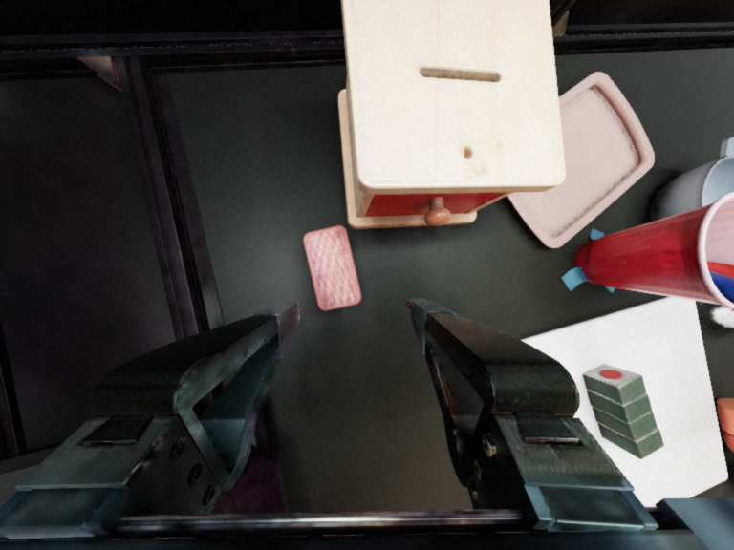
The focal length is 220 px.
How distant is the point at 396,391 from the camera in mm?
246

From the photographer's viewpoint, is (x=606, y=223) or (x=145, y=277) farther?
(x=606, y=223)

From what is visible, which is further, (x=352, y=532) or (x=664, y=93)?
(x=664, y=93)

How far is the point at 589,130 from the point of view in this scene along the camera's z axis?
0.289 metres

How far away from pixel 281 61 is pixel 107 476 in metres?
0.325

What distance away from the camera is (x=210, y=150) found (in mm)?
222

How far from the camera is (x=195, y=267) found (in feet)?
0.712

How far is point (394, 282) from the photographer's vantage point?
0.248 metres

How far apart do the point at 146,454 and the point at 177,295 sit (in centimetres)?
20.8

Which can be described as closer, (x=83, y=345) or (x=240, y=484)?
(x=240, y=484)

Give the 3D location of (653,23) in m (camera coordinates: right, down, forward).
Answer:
(0.400, -0.352, 0.305)

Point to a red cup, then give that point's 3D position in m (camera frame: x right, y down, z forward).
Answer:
(700, 233), at (0.265, -0.033, 0.174)

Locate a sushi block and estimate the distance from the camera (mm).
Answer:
(600,416), 266 mm

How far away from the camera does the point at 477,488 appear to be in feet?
0.199

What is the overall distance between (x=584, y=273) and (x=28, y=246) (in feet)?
1.927

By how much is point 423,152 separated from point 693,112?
509 millimetres

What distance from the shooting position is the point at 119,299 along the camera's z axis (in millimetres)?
209

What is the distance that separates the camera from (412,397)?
0.249m

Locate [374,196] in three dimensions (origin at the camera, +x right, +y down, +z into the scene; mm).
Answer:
(6, -64, 177)
